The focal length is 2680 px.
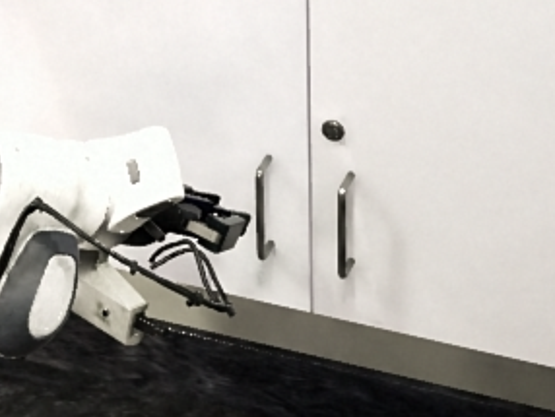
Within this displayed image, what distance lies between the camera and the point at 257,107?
2.406 m

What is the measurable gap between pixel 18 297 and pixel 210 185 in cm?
38.1

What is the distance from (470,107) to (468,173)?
72mm

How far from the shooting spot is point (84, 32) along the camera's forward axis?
2.424 meters

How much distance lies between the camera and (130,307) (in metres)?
2.239

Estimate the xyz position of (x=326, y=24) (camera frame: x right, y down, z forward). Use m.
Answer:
(0.043, -0.160, 2.321)

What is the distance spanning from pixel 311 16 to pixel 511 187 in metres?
0.232

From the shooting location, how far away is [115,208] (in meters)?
2.212

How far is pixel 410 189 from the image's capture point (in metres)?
2.400

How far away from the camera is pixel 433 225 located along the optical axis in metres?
2.416

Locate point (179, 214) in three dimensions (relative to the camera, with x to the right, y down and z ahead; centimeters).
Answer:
(-8.4, 0.5, 229.4)

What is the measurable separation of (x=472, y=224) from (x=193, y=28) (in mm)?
304

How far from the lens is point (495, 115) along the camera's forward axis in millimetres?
2316

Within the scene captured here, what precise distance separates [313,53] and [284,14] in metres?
0.044

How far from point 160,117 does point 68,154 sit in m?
0.283

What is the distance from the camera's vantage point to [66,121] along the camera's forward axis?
249.7cm

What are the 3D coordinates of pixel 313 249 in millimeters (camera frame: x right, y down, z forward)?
(33, 38, 2484)

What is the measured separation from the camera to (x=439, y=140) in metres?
2.355
